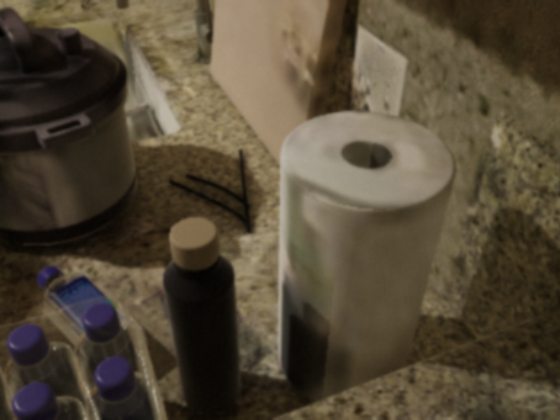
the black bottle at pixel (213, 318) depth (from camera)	51.7 centimetres
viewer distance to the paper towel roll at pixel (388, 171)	48.1 centimetres
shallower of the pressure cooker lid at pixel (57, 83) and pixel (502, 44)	pixel (502, 44)
